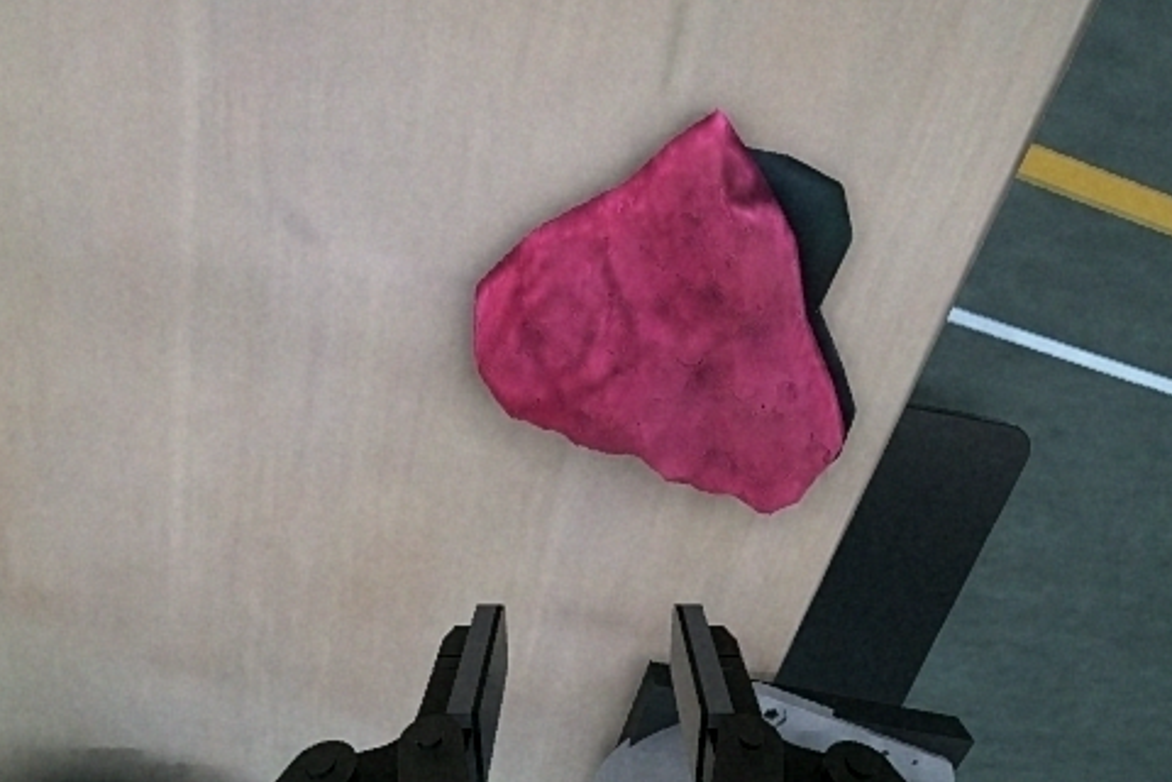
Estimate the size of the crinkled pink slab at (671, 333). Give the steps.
Physical size ~ 13.7 cm
Opposite edges: (625, 454), (745, 146)
Size in the image = sqrt((745 - 625)**2 + (454 - 146)**2) = 331 px
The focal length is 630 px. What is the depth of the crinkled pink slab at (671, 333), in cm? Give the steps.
Depth = focal length * physical size / size in the image = 630 * 13.7 / 331 = 26.1 cm
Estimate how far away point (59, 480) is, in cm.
30.9
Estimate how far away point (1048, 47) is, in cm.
25.6
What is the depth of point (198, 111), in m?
0.25
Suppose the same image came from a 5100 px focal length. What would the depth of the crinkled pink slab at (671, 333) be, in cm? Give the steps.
Depth = focal length * physical size / size in the image = 5100 * 13.7 / 331 = 211.1 cm
